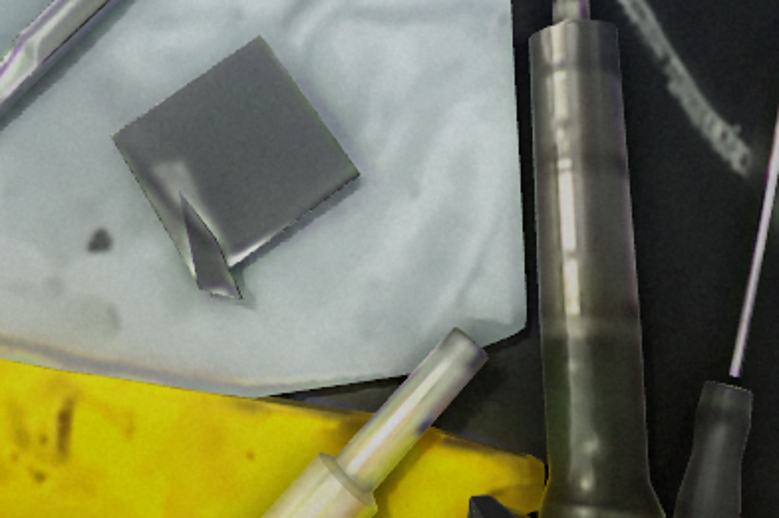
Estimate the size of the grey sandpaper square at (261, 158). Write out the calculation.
Real size ≈ 4.2 cm
Opposite edges: (162, 226), (319, 119)
Size in the image = √((319 - 162)² + (226 - 119)²) = 190 px
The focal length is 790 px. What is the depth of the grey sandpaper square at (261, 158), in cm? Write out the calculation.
Distance from the camera = focal length × real size / size in the image = 790 × 4.2 / 190 = 17.5 cm
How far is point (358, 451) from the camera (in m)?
0.168
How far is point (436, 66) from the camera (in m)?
0.178
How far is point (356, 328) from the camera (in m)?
0.177
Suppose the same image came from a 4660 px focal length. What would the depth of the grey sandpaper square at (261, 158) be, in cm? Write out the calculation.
Distance from the camera = focal length × real size / size in the image = 4660 × 4.2 / 190 = 103.0 cm
